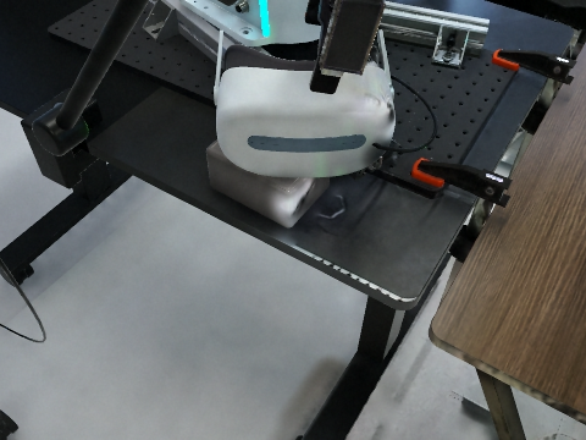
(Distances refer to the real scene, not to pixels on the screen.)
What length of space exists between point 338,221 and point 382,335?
0.54 metres

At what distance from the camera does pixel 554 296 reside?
593 mm

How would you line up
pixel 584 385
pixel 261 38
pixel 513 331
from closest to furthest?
pixel 584 385 < pixel 513 331 < pixel 261 38

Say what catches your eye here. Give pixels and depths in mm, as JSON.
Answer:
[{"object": "headset", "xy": [303, 121], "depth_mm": 531}, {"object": "rectangular box", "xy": [274, 202], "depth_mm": 615}]

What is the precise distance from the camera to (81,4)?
0.93 meters

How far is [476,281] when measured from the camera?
0.60 metres

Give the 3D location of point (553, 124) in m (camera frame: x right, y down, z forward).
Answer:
(0.337, -0.124, 0.768)

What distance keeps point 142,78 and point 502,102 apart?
483 mm

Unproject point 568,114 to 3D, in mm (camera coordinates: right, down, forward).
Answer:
(362, -139, 781)

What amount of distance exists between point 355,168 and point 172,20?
1.323 ft

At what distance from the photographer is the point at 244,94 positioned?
0.54m

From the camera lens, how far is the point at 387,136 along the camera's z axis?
56.8cm

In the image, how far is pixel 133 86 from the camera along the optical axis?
0.80m

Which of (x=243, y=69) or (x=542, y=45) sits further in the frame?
(x=542, y=45)

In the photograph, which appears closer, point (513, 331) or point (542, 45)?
point (513, 331)

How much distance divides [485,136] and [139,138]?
1.399 ft

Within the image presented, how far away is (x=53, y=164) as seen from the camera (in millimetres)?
724

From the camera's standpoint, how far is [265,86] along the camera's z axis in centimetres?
53.7
